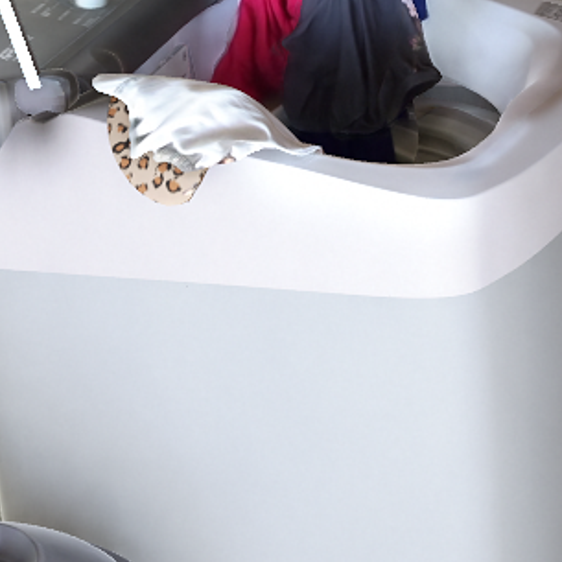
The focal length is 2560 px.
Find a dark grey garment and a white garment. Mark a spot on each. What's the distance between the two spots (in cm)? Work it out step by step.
Dark grey garment: pixel (328, 65), depth: about 335.0 cm
White garment: pixel (214, 124), depth: about 284.4 cm
Gap in the image plane: about 21.2 cm
Depth gap = 335.0 - 284.4 = 50.6 cm
Distance = sqrt(gap in the image plane^2 + depth gap^2) = sqrt(21.2^2 + 50.6^2) = 54.9 cm
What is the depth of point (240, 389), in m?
3.02
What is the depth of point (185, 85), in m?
2.88
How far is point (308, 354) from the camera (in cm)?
296.2
